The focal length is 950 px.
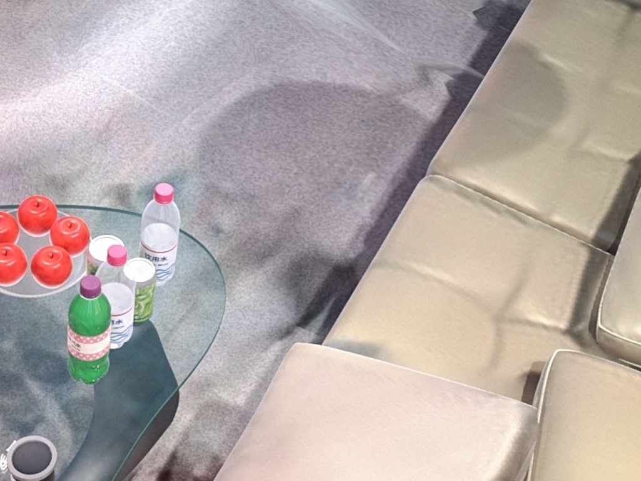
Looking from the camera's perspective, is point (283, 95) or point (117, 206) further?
point (283, 95)

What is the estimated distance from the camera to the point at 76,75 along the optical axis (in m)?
2.603

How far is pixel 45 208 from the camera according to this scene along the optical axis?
1.657m

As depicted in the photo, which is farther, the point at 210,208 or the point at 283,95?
the point at 283,95

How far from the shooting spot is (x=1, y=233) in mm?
1607

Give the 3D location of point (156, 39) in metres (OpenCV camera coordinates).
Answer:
(-0.481, -0.590, 2.778)

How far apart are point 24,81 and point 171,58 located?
422 millimetres

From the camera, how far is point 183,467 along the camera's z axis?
187.1 centimetres

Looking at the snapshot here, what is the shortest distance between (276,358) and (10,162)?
33.29 inches

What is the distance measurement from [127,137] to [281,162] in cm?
40.7

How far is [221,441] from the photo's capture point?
1.926m

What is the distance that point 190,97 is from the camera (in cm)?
262.9

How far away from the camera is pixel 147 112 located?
2555 millimetres

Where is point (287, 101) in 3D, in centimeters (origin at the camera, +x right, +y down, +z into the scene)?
(-9.3, -39.4, 269.4)

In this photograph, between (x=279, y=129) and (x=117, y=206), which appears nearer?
(x=117, y=206)

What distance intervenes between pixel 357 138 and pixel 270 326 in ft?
2.371

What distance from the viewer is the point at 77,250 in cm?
164.6
